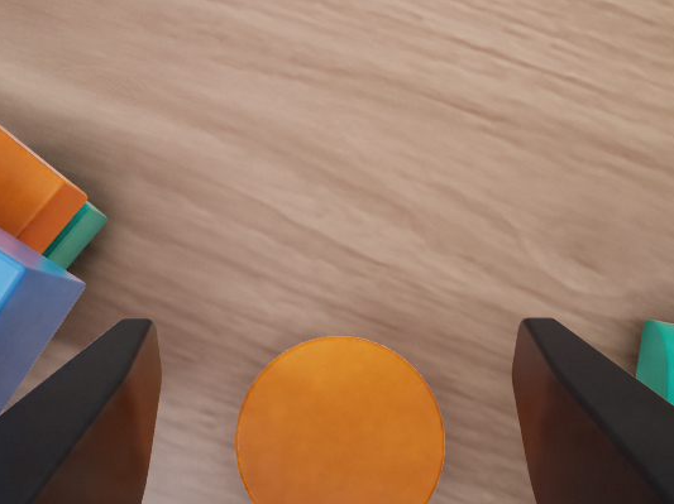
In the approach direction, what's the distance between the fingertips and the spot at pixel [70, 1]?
~10.1 centimetres
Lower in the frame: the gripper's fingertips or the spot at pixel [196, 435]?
The spot at pixel [196, 435]
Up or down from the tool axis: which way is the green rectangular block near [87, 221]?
Down
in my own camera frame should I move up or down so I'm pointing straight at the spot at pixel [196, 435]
Down
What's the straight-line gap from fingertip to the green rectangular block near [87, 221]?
~7.9 centimetres
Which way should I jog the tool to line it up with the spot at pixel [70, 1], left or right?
Left
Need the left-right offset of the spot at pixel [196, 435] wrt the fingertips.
2.8 centimetres left
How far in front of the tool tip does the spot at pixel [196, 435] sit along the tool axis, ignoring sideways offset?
~4.1 centimetres
